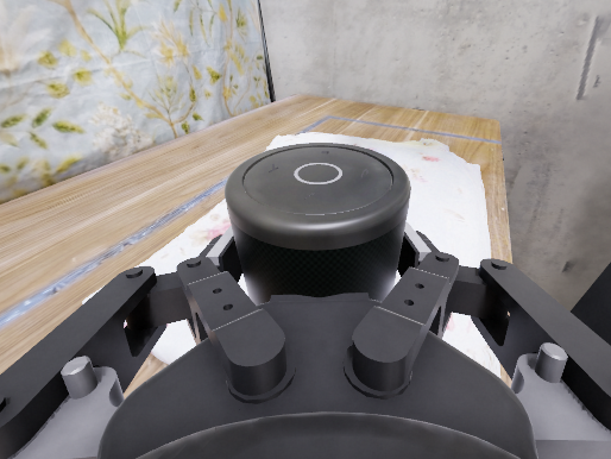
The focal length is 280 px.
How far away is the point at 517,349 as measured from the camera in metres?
0.079

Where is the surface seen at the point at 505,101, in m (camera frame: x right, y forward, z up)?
(0.607, 0.750, 0.388)

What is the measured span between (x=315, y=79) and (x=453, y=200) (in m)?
0.886

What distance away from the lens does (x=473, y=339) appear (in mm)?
192

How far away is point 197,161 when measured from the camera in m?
0.598

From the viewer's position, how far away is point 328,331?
0.245 ft

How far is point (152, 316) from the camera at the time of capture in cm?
10.6

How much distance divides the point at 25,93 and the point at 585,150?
1270 millimetres

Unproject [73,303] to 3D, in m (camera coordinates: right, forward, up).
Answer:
(-0.241, 0.324, -0.075)

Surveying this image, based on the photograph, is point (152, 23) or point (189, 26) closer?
point (152, 23)

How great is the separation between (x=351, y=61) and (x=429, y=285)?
1041 millimetres

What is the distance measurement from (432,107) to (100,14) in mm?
873

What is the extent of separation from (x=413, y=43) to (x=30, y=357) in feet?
3.366

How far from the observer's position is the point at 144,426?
0.057 meters

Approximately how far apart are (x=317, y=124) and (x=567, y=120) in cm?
71.3

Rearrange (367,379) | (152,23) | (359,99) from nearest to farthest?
(367,379), (152,23), (359,99)

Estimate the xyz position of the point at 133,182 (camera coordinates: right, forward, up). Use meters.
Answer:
(-0.308, 0.531, 0.091)

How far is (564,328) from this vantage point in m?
0.068

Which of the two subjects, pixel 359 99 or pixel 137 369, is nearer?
pixel 137 369

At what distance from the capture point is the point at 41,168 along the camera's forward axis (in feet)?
1.653

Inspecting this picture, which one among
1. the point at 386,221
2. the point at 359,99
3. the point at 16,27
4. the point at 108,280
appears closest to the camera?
the point at 386,221

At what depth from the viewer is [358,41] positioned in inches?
34.04

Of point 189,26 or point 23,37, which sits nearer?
point 23,37
